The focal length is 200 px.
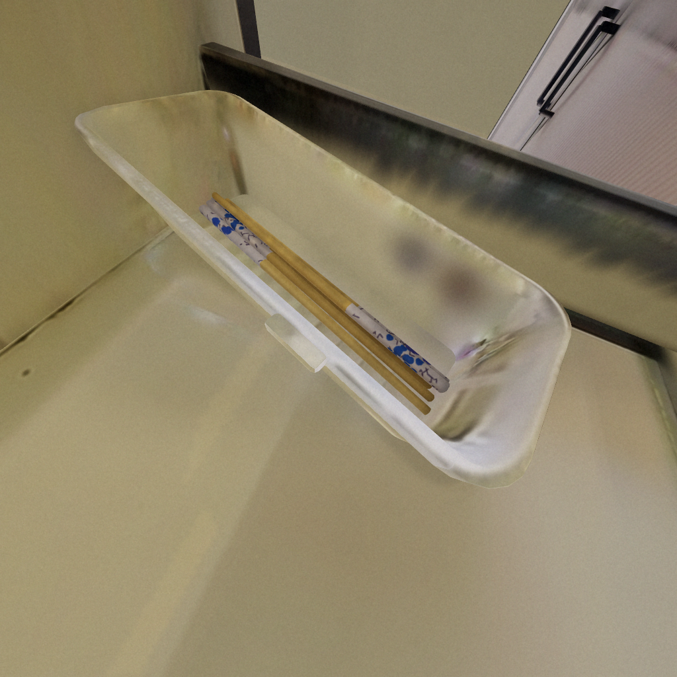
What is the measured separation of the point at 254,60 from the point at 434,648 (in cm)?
33.7

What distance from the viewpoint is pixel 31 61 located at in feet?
0.282

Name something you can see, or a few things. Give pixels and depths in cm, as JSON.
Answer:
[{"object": "chopstick", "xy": [234, 225], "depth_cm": 15.6}]

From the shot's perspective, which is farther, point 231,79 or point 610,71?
point 610,71

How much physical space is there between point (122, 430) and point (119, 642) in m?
0.078

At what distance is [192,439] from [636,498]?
0.257 m

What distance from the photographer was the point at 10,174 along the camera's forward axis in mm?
92

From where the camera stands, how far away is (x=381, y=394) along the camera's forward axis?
0.061 m

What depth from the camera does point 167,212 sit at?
8.2 cm

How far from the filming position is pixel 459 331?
12.7cm

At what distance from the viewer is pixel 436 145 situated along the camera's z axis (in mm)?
128

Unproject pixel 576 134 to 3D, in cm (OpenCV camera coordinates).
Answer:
(34.6, -29.7, 28.8)

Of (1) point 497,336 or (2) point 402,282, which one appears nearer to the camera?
(1) point 497,336

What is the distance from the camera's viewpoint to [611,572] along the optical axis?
101mm

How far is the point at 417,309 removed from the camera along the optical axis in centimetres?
13.8

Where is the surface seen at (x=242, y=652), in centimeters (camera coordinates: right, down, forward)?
(-3.7, 12.1, 7.7)

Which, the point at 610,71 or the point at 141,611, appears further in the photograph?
the point at 610,71

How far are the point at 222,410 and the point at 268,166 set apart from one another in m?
0.173
